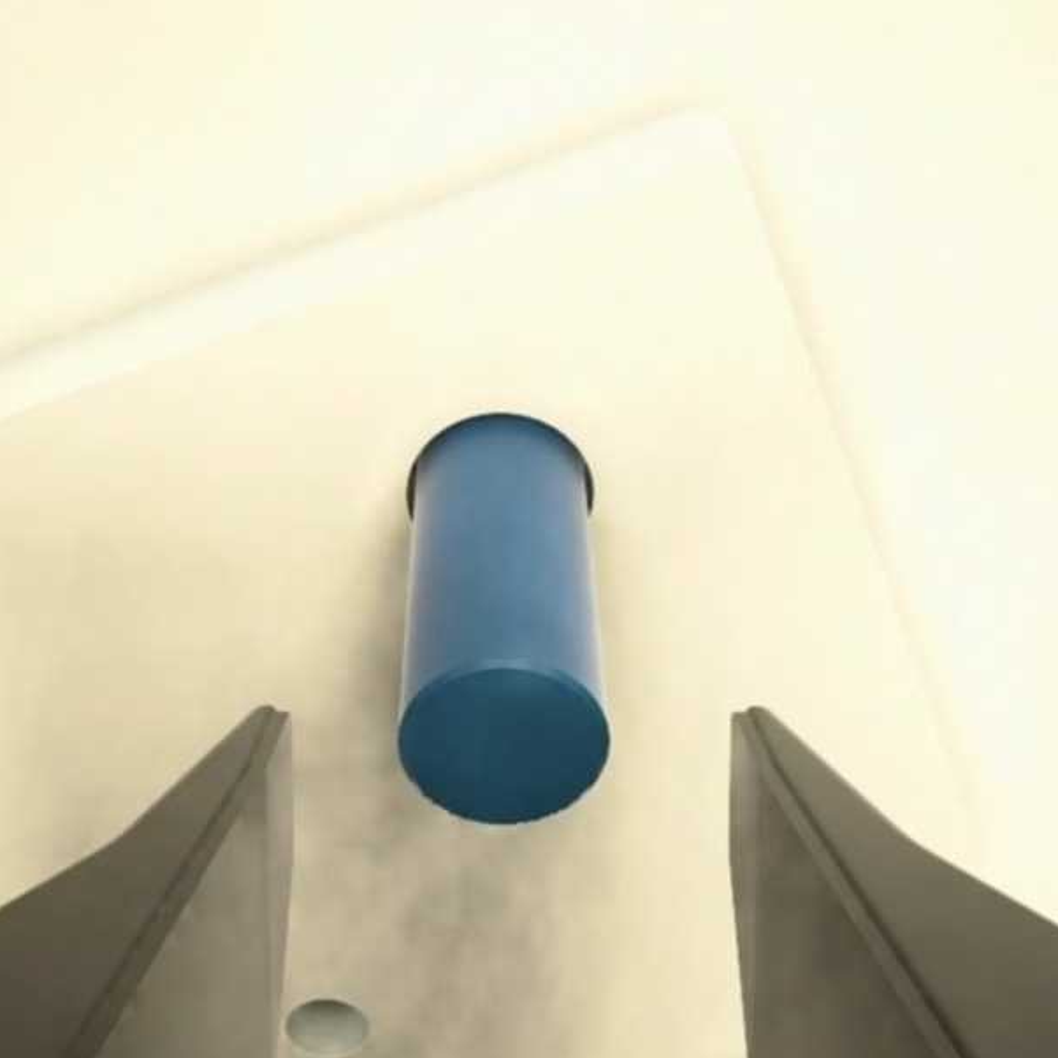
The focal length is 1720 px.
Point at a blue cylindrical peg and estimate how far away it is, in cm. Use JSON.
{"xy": [485, 731], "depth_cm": 12.8}
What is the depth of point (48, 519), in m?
0.161
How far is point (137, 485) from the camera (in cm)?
15.9
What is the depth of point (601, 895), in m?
0.185
